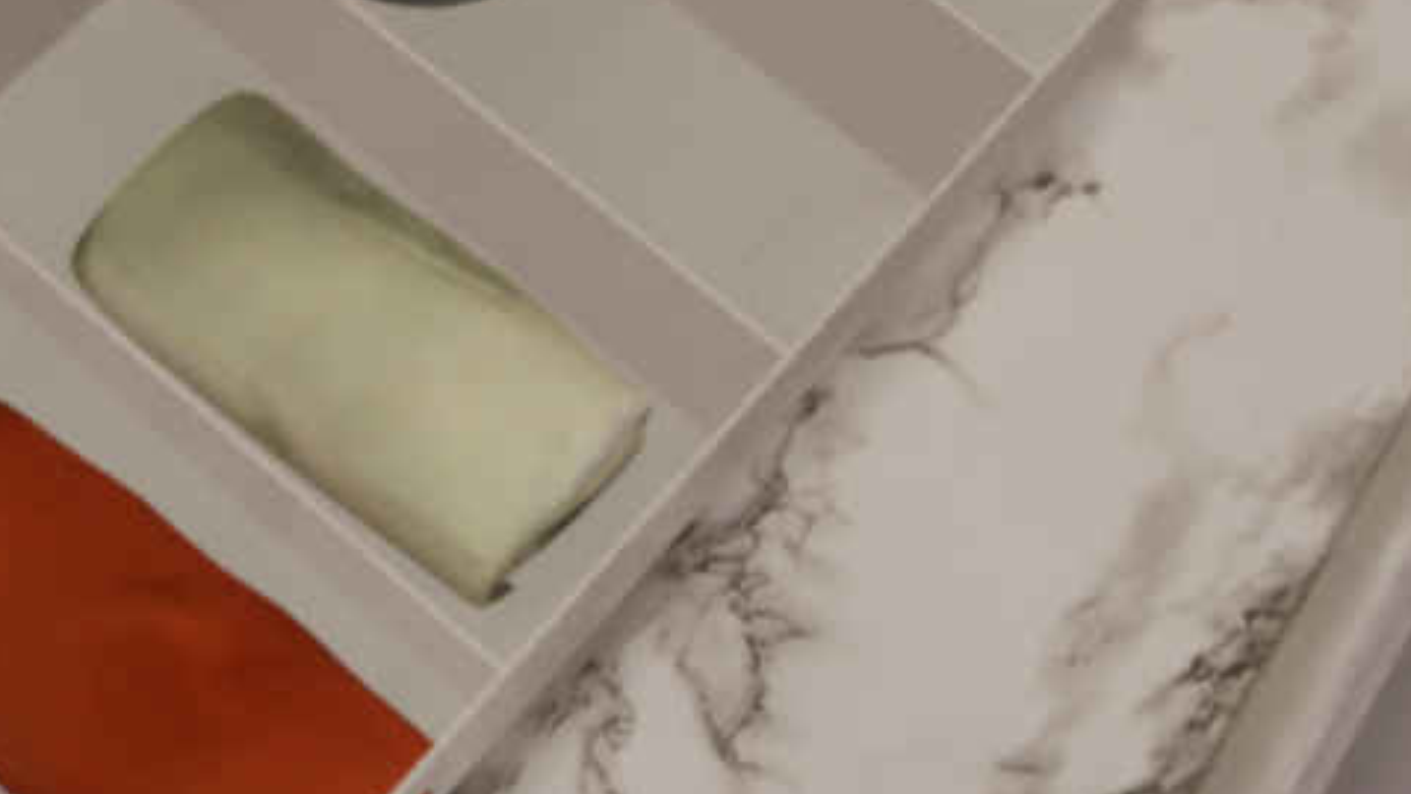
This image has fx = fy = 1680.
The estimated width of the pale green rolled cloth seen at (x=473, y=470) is 53mm.
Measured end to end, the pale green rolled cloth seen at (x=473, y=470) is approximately 104mm.
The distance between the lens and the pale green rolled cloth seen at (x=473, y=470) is 294mm.
